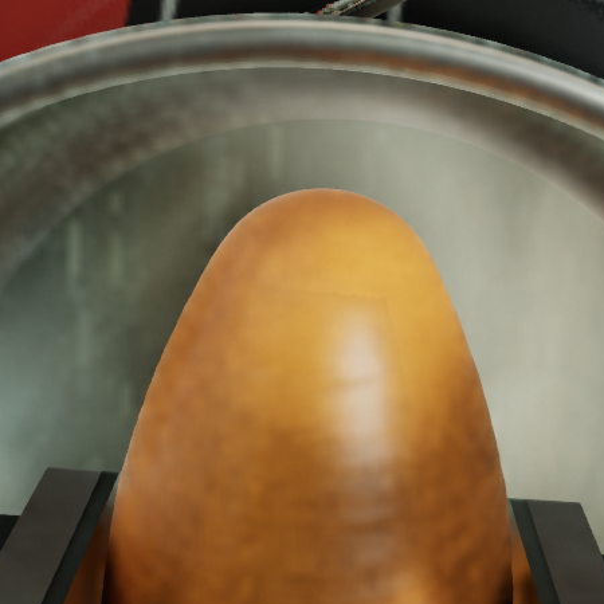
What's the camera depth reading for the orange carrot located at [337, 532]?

From where the picture was taken, the orange carrot located at [337, 532] is about 12.1 centimeters away.

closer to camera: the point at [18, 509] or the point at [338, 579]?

Between the point at [338, 579] and the point at [18, 509], the nearer to the camera turns out to be the point at [338, 579].

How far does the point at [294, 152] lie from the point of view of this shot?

The scene depth at the point at [294, 152] is 17.3 centimeters.

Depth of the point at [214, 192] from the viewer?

The range from the camera to the point at [214, 192] is 17.5 centimeters.

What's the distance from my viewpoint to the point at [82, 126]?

The image puts the point at [82, 126] at a depth of 17.2 centimeters.

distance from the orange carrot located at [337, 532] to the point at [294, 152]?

Measured point to point, the orange carrot located at [337, 532] and the point at [294, 152] are 6.2 centimeters apart.

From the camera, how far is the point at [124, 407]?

The scene depth at the point at [124, 407] is 18.3 centimeters.

